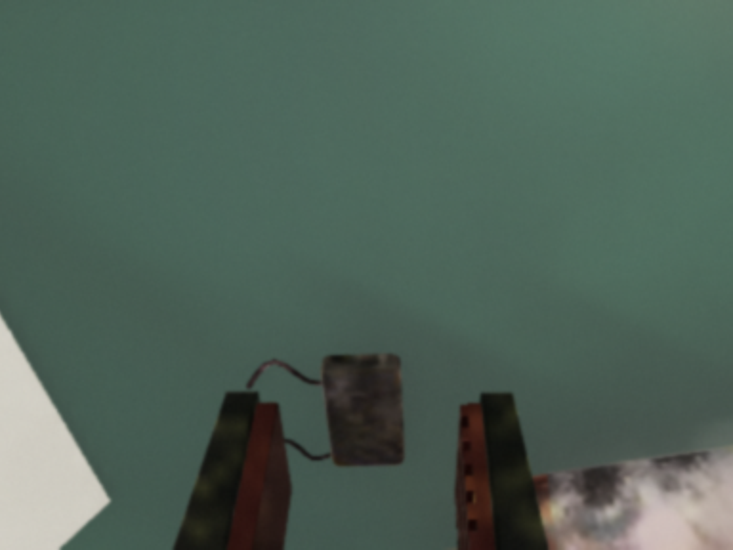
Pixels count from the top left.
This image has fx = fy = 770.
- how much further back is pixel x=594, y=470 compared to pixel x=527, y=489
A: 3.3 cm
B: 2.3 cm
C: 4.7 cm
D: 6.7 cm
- D
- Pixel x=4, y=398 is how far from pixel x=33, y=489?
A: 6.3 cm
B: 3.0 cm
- B
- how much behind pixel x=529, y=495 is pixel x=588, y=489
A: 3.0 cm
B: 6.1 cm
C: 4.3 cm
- B
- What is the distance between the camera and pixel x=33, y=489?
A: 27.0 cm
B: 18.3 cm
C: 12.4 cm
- B
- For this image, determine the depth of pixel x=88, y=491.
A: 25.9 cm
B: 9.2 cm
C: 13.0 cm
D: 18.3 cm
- D
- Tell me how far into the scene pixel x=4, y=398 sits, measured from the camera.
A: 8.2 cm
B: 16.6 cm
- B
